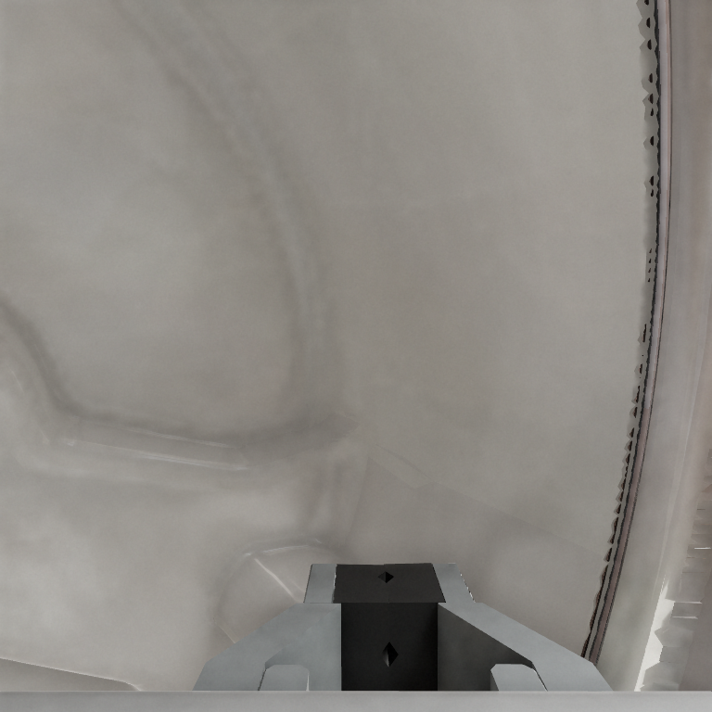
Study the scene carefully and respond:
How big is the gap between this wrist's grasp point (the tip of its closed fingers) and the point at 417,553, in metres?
0.020

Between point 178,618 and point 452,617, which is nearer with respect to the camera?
point 452,617

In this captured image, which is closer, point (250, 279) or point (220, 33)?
point (220, 33)

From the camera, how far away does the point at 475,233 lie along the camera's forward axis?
9.0 centimetres

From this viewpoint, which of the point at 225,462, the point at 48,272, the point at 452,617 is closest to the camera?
the point at 452,617

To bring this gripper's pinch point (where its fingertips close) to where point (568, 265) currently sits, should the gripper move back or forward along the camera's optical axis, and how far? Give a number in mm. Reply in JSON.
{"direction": "back", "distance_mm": 17}

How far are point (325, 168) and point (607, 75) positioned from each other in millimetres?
63

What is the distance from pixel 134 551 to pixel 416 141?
0.103 m

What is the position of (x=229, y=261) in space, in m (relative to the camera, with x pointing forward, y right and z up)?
(0.119, -0.033, 0.024)

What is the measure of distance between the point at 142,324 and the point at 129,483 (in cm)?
3.6

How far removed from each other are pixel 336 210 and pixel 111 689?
13.5 centimetres

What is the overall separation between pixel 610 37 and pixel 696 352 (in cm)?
4.7

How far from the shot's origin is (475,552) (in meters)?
0.103

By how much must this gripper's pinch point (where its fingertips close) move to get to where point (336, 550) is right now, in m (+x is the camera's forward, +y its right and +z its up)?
(0.033, -0.011, -0.005)

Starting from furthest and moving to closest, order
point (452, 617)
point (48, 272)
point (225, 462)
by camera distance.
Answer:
point (225, 462) → point (48, 272) → point (452, 617)

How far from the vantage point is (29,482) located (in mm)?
85

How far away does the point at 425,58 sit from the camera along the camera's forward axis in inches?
3.03

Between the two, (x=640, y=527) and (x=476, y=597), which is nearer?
(x=640, y=527)

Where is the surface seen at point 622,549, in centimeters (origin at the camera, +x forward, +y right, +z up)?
(8.2, 4.7, -3.4)

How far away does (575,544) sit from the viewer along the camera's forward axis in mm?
88

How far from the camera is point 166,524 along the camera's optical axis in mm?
104

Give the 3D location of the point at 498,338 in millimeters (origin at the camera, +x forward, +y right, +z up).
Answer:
(96, 29, 4)

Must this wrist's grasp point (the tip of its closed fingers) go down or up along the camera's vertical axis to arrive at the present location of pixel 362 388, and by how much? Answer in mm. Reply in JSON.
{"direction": "up", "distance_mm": 40}

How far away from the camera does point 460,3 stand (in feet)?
0.222

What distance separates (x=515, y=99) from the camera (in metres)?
0.072

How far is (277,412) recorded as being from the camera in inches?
5.41

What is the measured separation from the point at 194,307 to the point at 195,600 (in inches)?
2.80
